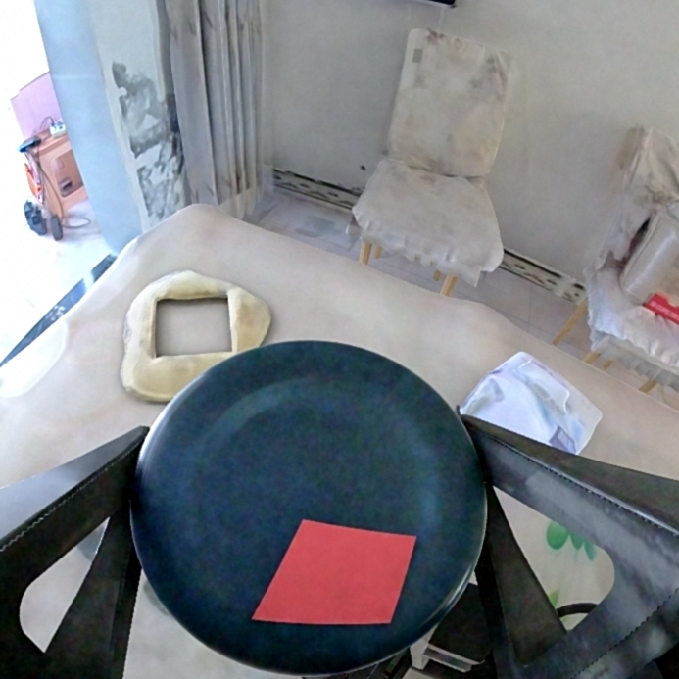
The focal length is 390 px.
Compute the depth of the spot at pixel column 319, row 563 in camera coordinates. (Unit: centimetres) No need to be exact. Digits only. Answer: 6
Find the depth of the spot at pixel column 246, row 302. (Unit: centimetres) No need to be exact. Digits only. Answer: 42
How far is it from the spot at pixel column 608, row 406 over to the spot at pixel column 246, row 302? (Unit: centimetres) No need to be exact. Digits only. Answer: 46
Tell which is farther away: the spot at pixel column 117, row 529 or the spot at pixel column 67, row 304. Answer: spot at pixel column 67, row 304
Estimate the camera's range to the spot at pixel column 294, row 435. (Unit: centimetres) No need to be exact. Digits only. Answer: 7
